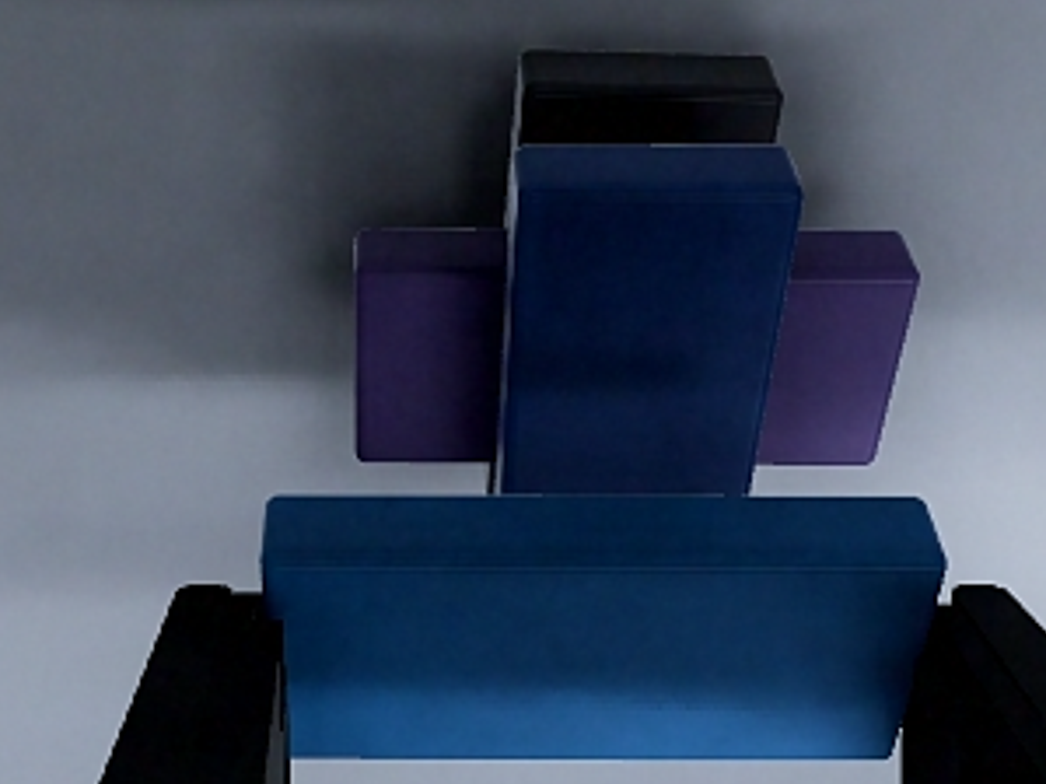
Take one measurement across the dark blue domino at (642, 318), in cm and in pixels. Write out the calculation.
Real size ≈ 2.0 cm
Opposite edges: (504, 311), (779, 326)
Size in pixels = sqrt((779 - 504)^2 + (326 - 311)^2) = 275 px
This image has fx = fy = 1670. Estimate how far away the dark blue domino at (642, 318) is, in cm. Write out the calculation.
Distance from the camera = focal length * real size / size in pixels = 1670 * 2.0 / 275 = 12.1 cm
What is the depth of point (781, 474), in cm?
15.7
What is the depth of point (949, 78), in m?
0.13
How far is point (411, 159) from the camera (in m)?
0.14
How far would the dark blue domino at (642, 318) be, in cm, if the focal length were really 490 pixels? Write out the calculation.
Distance from the camera = focal length * real size / size in pixels = 490 * 2.0 / 275 = 3.6 cm
